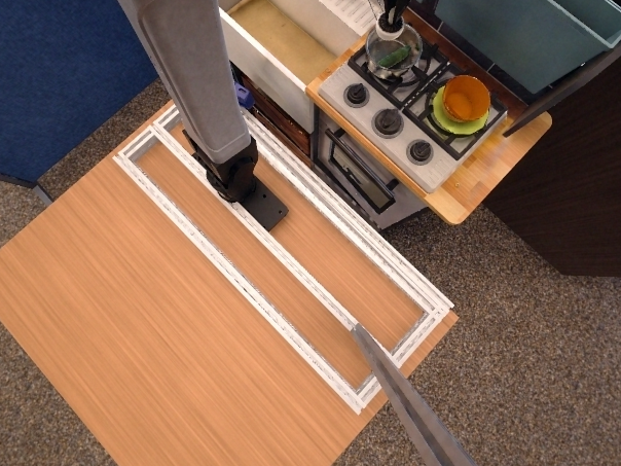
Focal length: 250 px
Need depth of the stove knob seen at (384, 124) from the camera. Answer: I'd say 17 inches.
Compute the depth of the green vegetable seen at (388, 62) in camera coordinates. Answer: Somewhere near 17 inches.
please estimate depth for the spot at (201, 419) Answer: About 16 inches from the camera.
Say whether the mushroom seen at (386, 31) sits closer to the lens than the spot at (432, 220) does. Return a boolean. Answer: True
the spot at (167, 399) further from lens than the spot at (62, 447)
Return a boolean. Answer: False
What's the z-distance of the orange container seen at (474, 94) from the camera? Answer: Close to 17 inches.
How far back from the lens is the spot at (118, 349)? Answer: It's 17 inches away.
distance camera the spot at (327, 261) Answer: I'd estimate 17 inches.
